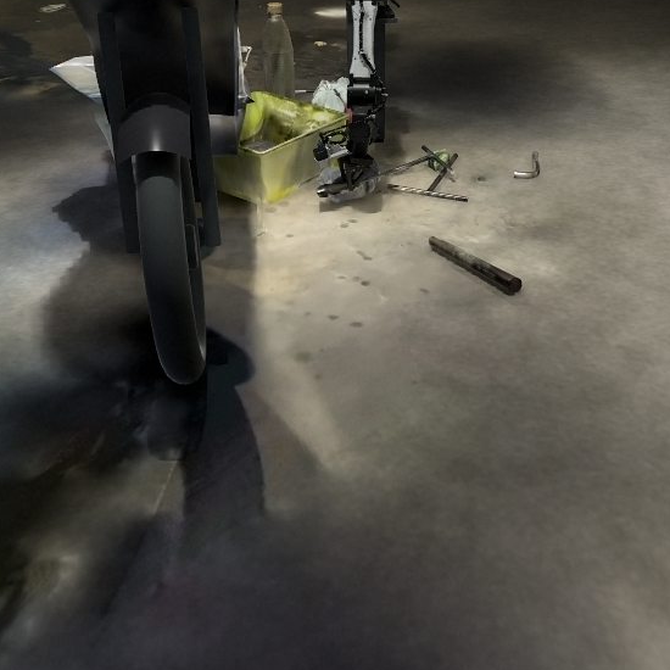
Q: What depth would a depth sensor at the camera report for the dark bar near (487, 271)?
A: About 6 feet
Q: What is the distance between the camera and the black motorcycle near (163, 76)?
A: About 6 feet
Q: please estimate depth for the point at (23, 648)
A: About 4 feet
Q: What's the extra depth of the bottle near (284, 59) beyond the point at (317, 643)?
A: About 5 feet
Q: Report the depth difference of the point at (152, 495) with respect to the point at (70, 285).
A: About -2 feet
